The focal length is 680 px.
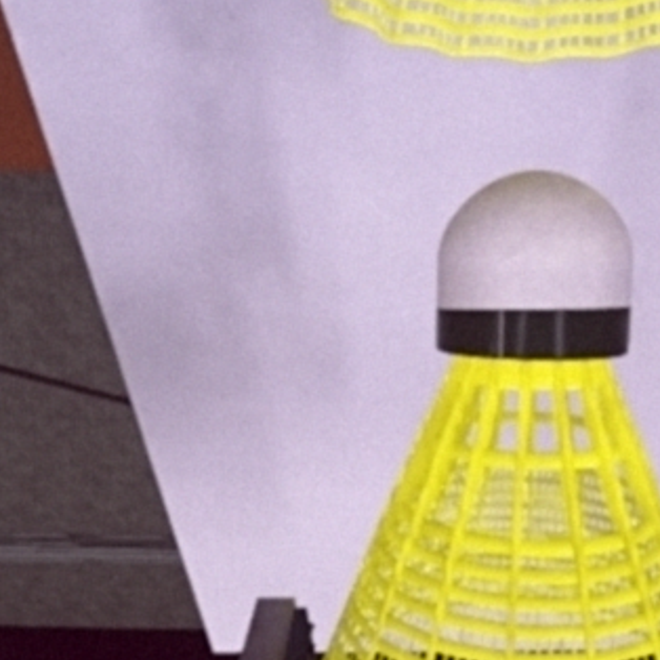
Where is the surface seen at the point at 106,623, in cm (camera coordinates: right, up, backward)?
(-49.1, -66.2, -155.4)

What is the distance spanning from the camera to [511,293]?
0.081 meters

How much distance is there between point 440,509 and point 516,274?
0.052m

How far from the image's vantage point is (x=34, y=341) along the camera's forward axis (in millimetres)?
1139

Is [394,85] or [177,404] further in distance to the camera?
[177,404]

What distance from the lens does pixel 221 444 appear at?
37.2 cm

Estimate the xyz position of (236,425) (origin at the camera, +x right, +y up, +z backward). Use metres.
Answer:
(-0.047, -0.052, -0.363)

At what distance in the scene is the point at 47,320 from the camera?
1.114 m

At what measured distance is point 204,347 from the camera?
339 millimetres

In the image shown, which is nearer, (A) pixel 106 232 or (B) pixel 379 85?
(B) pixel 379 85

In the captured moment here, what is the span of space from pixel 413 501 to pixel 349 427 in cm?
24.8

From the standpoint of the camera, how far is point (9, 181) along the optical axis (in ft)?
3.272

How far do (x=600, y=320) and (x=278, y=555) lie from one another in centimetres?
37.1

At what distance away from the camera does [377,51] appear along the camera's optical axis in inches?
10.19

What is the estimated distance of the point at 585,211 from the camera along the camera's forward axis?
8.1cm

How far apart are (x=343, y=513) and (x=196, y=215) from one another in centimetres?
18.8
